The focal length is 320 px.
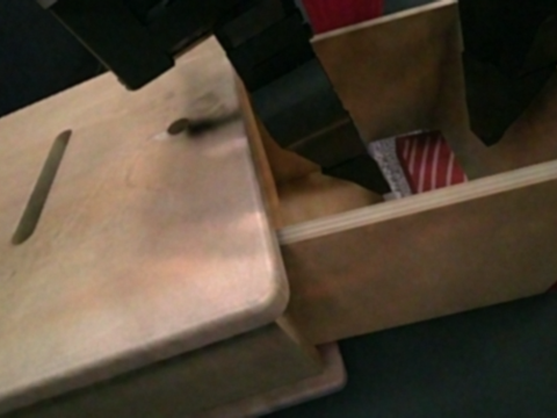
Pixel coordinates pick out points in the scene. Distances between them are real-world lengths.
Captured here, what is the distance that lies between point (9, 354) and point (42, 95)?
13.57 inches

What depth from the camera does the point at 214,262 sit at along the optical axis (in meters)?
0.070

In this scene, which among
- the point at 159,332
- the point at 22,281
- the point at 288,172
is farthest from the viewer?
the point at 288,172

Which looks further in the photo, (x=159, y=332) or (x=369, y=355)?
(x=369, y=355)

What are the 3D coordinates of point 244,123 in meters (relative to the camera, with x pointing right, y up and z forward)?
(-0.011, 0.027, 0.101)

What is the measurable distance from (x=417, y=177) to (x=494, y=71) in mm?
59

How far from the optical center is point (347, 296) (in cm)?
11.1

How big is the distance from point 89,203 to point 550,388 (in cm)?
18.1

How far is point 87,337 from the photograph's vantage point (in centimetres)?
6.9

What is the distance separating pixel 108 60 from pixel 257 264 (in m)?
0.058

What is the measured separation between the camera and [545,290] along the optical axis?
0.457 feet

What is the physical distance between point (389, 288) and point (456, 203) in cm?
4.5

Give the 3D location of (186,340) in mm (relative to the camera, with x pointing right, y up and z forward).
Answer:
(-19, -27, 64)

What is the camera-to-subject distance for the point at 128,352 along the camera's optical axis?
6.4cm

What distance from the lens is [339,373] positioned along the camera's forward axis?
5.48 inches

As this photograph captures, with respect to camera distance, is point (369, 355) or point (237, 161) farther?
point (369, 355)

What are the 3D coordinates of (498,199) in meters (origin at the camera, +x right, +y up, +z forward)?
(0.056, 0.002, 0.079)

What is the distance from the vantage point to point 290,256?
8.5 centimetres

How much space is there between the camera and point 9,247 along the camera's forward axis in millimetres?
97

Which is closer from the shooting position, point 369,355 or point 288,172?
point 369,355

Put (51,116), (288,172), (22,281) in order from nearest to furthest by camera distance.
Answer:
(22,281)
(51,116)
(288,172)

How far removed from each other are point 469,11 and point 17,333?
0.530ft

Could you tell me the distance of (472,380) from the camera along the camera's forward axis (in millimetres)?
132
